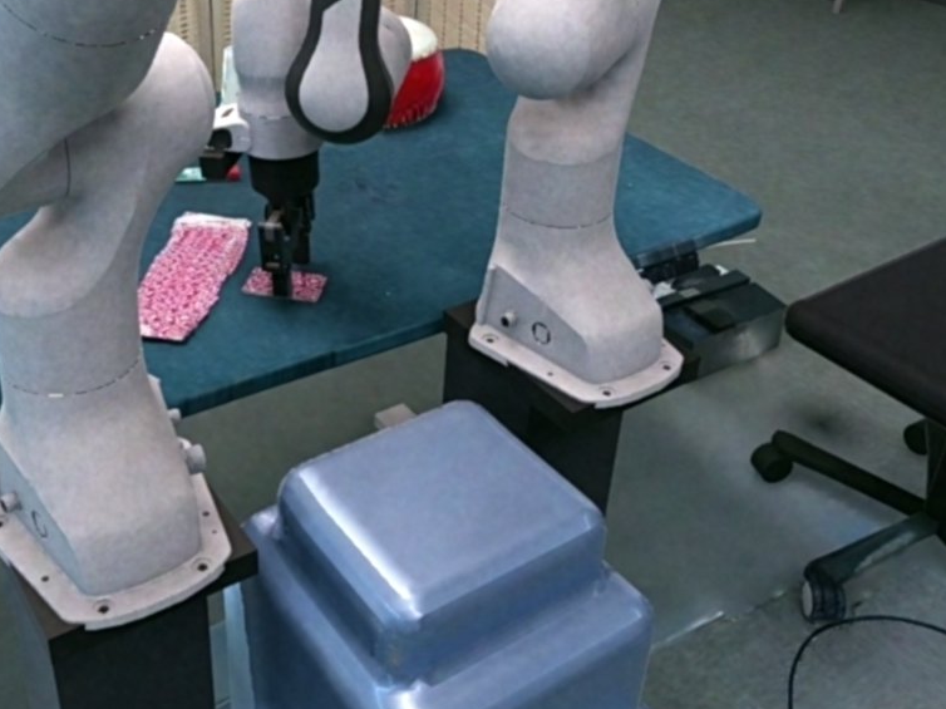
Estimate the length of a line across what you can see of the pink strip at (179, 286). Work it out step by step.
Real span ~ 8.9 cm
Endpoints: (141, 283), (218, 291)
Span in pixels = sqrt((218 - 141)**2 + (291 - 283)**2) = 77 px
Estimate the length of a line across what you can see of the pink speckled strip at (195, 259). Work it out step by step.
Real span ~ 9.7 cm
Endpoints: (155, 256), (236, 263)
Span in pixels = sqrt((236 - 155)**2 + (263 - 256)**2) = 81 px
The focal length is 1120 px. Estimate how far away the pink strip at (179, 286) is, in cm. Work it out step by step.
Distance from the camera = focal length * real span / span in pixels = 1120 * 8.9 / 77 = 129.5 cm
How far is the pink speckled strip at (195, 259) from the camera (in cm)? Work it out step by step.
Distance from the camera = focal length * real span / span in pixels = 1120 * 9.7 / 81 = 134.1 cm
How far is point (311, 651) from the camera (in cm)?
91.1
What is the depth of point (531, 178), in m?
1.05
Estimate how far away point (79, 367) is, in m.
0.82
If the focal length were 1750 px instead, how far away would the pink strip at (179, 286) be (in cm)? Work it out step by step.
Distance from the camera = focal length * real span / span in pixels = 1750 * 8.9 / 77 = 202.3 cm
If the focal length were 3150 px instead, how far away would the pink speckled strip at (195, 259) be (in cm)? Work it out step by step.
Distance from the camera = focal length * real span / span in pixels = 3150 * 9.7 / 81 = 377.2 cm
